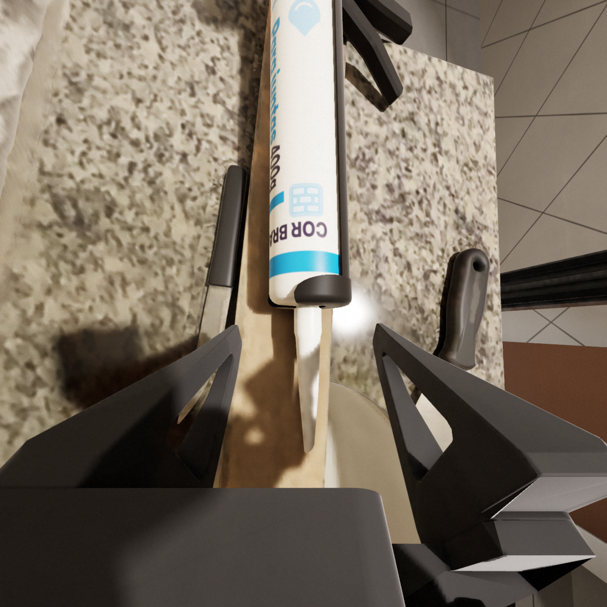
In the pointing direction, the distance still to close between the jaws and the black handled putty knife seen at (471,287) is 8.7 cm.
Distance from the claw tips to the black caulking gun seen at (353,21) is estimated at 25.8 cm.
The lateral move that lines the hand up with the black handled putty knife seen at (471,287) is 15.1 cm to the right.
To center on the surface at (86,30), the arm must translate left.
